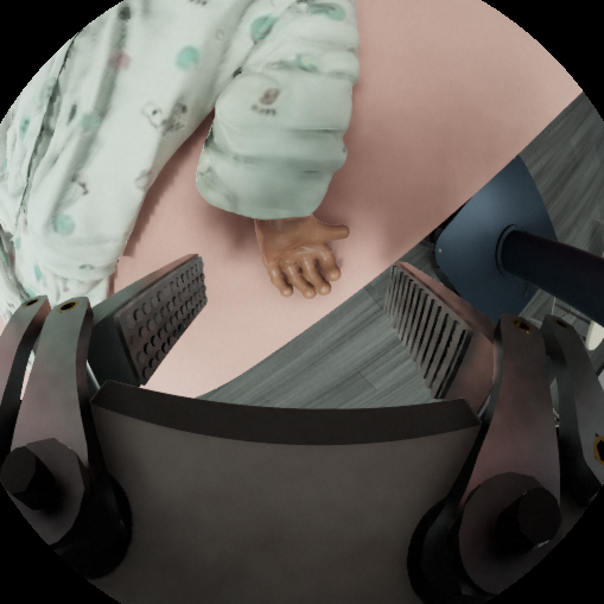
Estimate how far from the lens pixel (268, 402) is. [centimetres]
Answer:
About 118 centimetres
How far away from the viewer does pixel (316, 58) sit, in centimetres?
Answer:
About 6 centimetres
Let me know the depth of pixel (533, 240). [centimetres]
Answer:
About 46 centimetres
